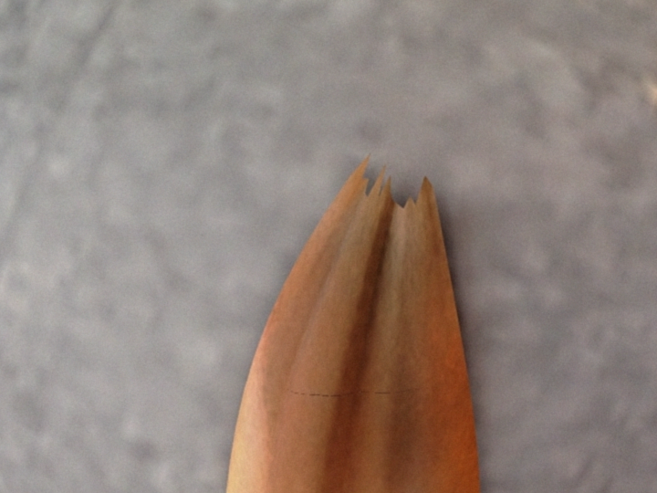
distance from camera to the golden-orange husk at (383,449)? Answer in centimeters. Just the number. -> 11.8
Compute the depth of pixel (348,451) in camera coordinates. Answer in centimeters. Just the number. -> 12.0
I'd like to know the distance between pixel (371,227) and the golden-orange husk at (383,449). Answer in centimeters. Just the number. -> 5.5
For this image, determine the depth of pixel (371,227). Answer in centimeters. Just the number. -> 12.1
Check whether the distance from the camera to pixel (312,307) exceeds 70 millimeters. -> Yes.
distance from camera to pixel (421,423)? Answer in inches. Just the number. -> 4.7
